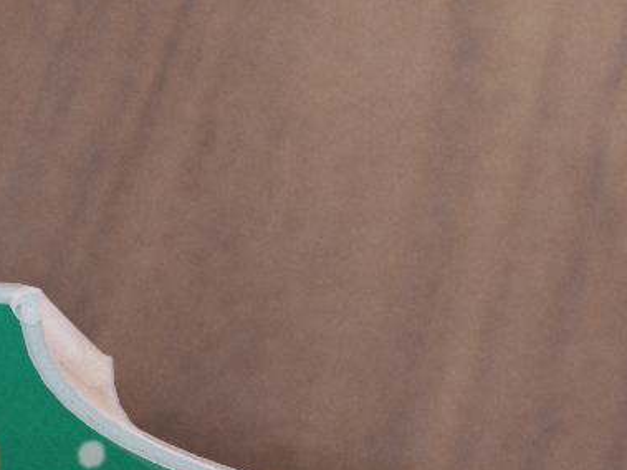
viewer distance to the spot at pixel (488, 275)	0.139m
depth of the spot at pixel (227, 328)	0.139m
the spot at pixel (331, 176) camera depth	0.142m
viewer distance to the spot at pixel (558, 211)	0.140m
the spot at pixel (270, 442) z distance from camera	0.137m
